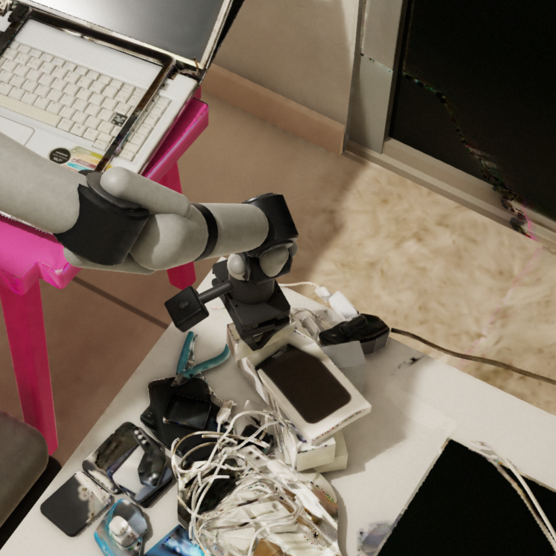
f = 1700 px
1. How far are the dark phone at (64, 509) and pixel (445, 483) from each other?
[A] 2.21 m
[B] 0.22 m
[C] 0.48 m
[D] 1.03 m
C
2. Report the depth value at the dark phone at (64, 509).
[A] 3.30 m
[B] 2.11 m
B
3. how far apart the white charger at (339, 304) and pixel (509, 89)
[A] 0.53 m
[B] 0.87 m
A
